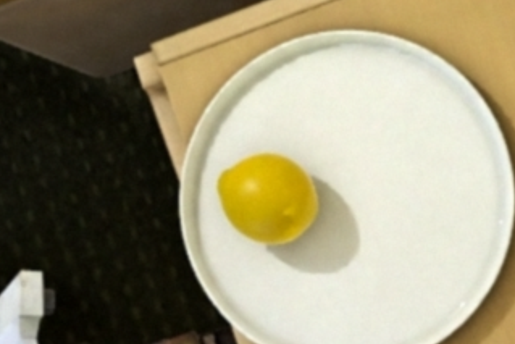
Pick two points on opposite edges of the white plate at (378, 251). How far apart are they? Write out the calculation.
Actual size: about 26.4 cm
Edges: (179, 200), (514, 200)
Size in the image = 514 - 179 = 335 px
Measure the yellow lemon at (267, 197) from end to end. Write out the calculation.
Actual size: about 7.2 cm
Edges: (247, 156), (289, 240)
Size in the image = sqrt((289 - 247)^2 + (240 - 156)^2) = 94 px
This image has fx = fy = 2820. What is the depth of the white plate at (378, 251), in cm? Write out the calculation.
Distance = focal length * actual size / size in the image = 2820 * 26.4 / 335 = 222.2 cm
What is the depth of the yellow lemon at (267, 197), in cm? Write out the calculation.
Distance = focal length * actual size / size in the image = 2820 * 7.2 / 94 = 216.0 cm
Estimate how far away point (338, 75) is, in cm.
221.7
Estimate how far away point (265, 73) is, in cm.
222.4
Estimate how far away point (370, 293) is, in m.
2.204
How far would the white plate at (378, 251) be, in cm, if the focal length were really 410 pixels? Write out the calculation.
Distance = focal length * actual size / size in the image = 410 * 26.4 / 335 = 32.3 cm
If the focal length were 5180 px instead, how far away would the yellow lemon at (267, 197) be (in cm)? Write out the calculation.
Distance = focal length * actual size / size in the image = 5180 * 7.2 / 94 = 396.8 cm
